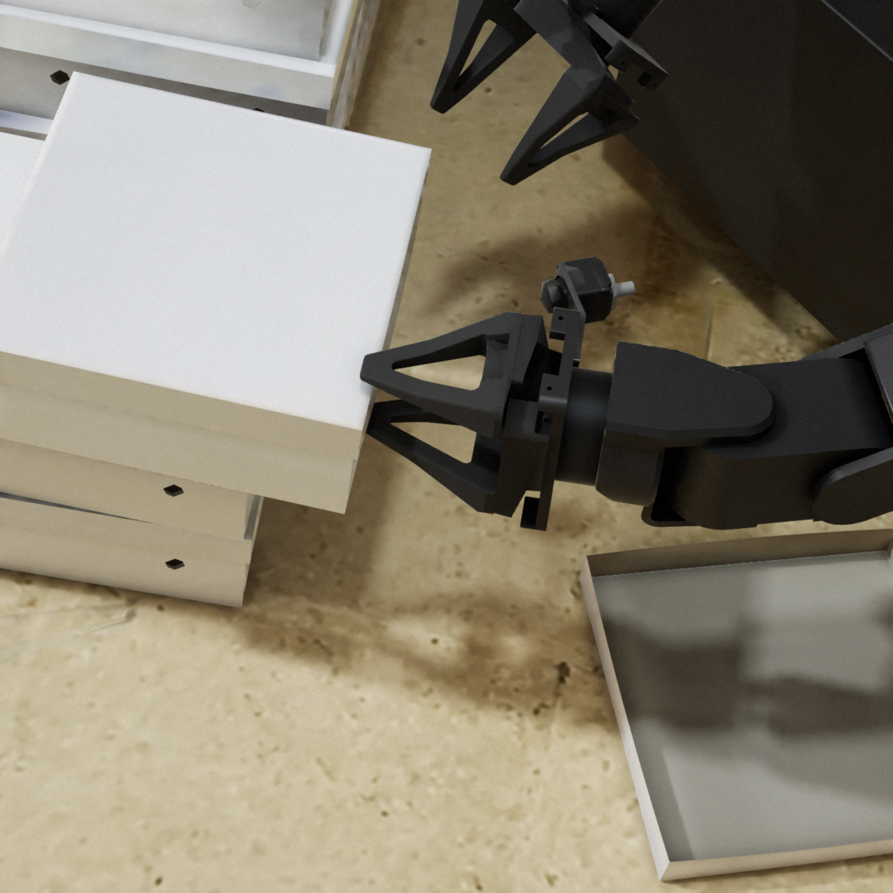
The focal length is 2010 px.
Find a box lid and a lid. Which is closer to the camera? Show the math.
Box lid: at (795, 709), depth ≈ 117.9 cm
Lid: at (179, 294), depth ≈ 100.9 cm
Comparison: 100.9 < 117.9
Closer: lid
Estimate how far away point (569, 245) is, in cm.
137.8
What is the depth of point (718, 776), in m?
1.146
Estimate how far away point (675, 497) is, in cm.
99.2
